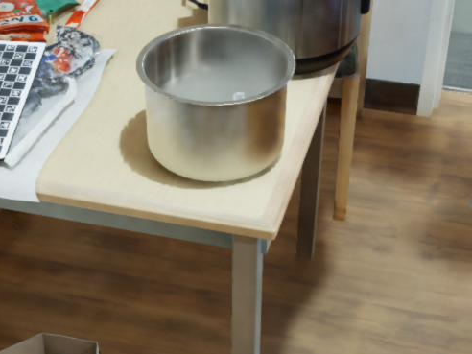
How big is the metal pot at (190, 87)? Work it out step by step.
Physical size: about 21.1 cm
Edges: (145, 102), (285, 102)
Size in pixels = 285 - 145 = 140 px
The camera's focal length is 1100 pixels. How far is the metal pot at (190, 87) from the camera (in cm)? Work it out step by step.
Depth = focal length * physical size / size in pixels = 1100 * 21.1 / 140 = 165.8 cm
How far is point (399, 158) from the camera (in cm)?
303.8
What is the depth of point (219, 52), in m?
1.783
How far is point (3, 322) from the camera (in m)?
2.579
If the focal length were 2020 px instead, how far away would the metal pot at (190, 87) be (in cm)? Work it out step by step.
Depth = focal length * physical size / size in pixels = 2020 * 21.1 / 140 = 304.4 cm
